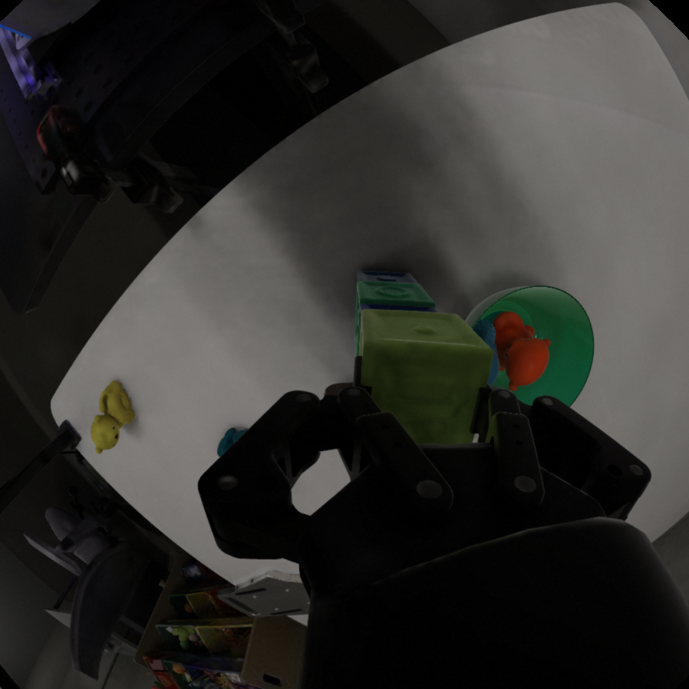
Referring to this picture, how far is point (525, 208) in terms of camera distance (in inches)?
11.53

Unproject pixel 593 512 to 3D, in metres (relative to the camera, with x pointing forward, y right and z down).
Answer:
(0.060, 0.066, 0.043)

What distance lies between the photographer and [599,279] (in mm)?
312

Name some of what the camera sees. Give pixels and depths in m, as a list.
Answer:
- yellow animal toy (120, 400): 0.373 m
- grey metal plate (257, 595): 0.530 m
- chair (90, 544): 0.874 m
- green cube (390, 289): 0.256 m
- orange toy monkey (512, 353): 0.282 m

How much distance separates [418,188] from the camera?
0.294 m

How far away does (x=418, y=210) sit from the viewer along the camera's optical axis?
0.302 m

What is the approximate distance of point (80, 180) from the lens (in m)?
0.154

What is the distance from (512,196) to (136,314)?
1.489 feet

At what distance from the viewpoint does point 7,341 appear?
1.053 meters

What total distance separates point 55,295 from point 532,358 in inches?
60.83

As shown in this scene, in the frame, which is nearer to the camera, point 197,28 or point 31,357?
point 197,28

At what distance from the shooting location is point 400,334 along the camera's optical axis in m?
0.139

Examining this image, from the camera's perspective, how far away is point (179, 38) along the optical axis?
15.3 cm

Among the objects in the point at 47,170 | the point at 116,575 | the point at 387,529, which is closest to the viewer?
the point at 387,529

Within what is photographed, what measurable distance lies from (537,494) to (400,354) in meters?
0.074

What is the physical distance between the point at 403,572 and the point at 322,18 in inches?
47.10

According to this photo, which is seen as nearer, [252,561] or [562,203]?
[562,203]

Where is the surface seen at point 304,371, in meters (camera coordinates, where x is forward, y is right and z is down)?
(0.366, -0.045, 0.031)
